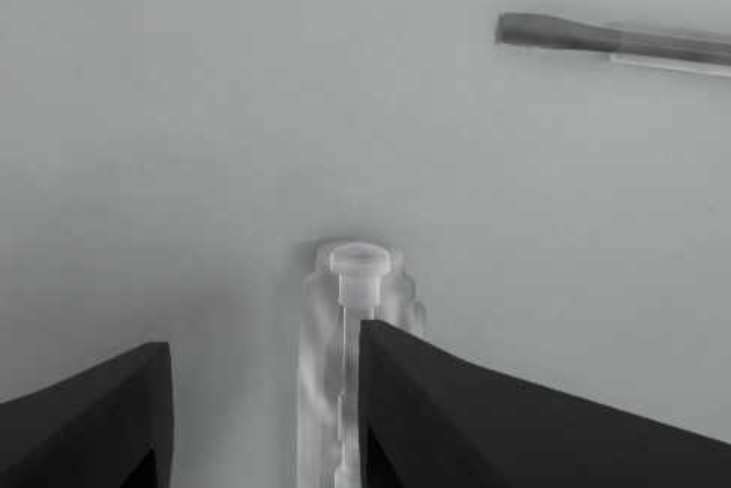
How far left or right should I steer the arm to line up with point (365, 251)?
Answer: 0.014 m right
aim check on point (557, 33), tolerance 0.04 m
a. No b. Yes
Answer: a.
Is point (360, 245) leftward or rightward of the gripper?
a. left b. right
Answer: b.
